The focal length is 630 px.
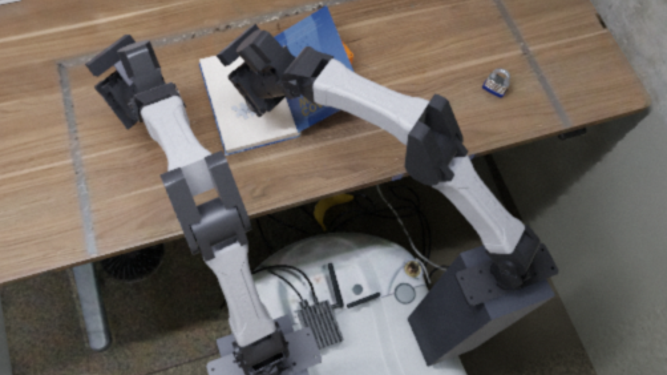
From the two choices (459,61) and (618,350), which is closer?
(459,61)

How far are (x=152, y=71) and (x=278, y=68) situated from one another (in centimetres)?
20.9

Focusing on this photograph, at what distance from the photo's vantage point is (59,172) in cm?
126.3

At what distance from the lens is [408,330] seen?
177.0cm

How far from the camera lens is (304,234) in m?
2.16

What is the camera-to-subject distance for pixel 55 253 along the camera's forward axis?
119.4 cm

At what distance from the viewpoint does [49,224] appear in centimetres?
121.7

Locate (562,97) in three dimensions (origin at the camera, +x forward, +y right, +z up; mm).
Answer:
(1432, 518, 203)

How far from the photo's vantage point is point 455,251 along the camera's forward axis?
7.132ft

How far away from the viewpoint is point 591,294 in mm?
1940

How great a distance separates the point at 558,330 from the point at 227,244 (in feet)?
5.02

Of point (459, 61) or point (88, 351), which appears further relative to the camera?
point (88, 351)

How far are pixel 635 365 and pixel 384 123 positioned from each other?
4.200 ft

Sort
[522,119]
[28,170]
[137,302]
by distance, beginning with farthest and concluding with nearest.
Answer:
[137,302], [522,119], [28,170]

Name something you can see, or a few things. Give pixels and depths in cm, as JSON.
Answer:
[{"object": "padlock", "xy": [496, 88], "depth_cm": 140.0}]

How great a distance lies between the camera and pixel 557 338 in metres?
2.08

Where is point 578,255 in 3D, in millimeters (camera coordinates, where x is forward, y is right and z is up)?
(1953, 751, -209)

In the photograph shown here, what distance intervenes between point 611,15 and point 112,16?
117.8cm
